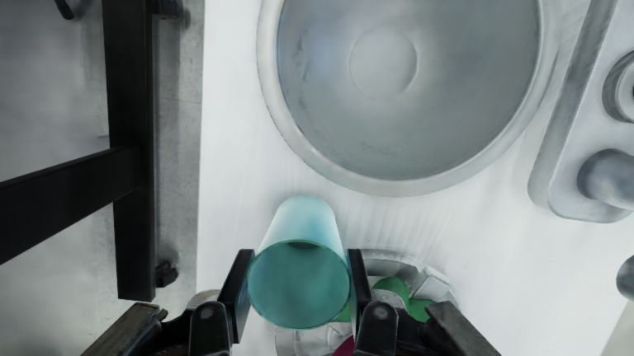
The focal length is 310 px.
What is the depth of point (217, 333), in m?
0.100
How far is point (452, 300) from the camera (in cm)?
20.5
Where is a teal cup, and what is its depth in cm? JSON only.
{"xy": [288, 259], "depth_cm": 18.9}
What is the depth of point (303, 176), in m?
0.193
